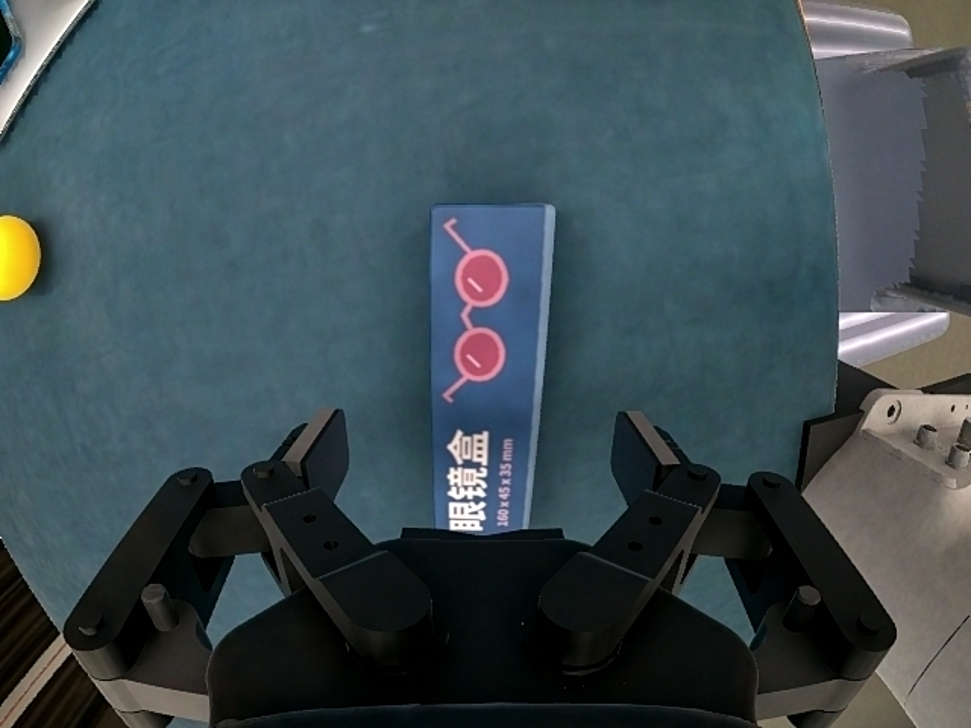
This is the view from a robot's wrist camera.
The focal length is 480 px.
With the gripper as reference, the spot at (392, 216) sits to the left.
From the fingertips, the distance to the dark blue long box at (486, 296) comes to fifty-four millimetres.
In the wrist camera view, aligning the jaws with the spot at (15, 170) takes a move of three hundred three millimetres left and one hundred thirty millimetres up.
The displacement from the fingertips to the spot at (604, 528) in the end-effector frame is seventy millimetres right, ninety-nine millimetres down and seventy-three millimetres forward.
